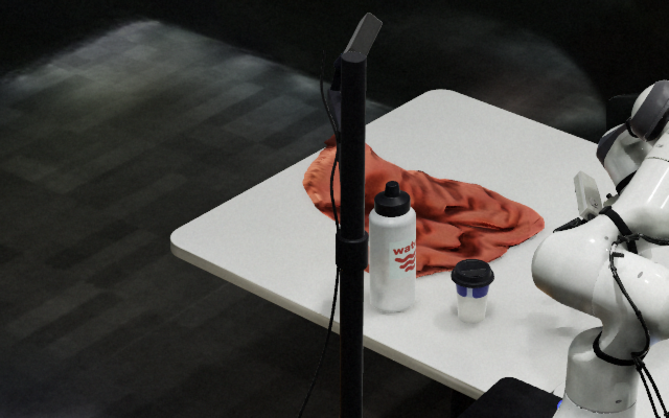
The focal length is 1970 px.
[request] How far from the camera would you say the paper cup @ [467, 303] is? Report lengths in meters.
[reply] 3.68 meters
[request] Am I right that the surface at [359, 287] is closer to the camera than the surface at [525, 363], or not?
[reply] yes
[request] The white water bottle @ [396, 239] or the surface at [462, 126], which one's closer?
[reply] the white water bottle @ [396, 239]
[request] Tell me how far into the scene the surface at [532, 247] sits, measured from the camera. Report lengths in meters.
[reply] 3.95 meters
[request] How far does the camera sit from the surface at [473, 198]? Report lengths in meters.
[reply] 4.10 meters
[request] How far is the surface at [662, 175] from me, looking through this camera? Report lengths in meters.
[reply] 2.91 meters
